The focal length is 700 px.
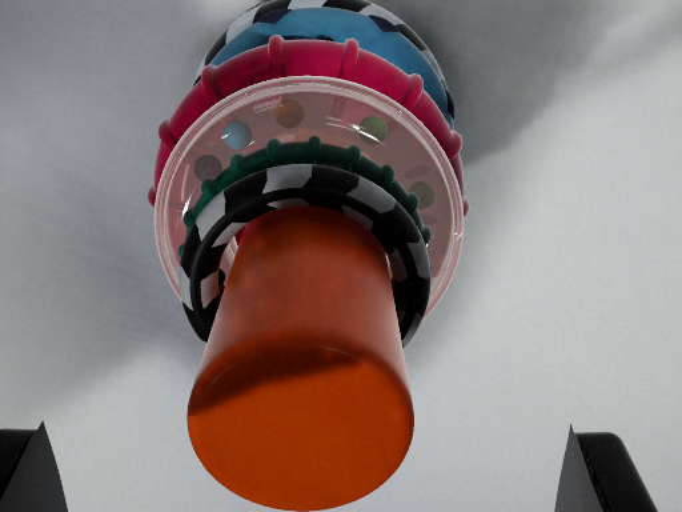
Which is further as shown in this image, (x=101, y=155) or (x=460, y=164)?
(x=101, y=155)

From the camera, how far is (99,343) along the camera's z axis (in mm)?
343

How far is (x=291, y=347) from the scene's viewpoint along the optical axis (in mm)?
114

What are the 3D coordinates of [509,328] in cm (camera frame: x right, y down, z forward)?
(8.2, 3.5, 34.1)

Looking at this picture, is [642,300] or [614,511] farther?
[642,300]

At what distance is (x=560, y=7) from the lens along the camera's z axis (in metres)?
0.273

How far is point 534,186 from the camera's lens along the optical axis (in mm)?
307

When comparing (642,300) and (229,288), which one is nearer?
(229,288)

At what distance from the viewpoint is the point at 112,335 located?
0.341 meters

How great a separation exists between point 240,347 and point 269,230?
0.151 ft

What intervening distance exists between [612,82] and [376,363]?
21.9 cm

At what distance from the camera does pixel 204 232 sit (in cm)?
15.7

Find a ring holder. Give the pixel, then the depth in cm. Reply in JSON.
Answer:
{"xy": [275, 352], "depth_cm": 11.5}

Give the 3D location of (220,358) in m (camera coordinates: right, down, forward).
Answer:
(-0.020, 0.017, 0.117)

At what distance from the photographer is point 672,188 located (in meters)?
0.308

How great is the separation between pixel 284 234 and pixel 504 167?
0.578 feet

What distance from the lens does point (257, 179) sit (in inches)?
6.05

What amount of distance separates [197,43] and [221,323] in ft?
0.594
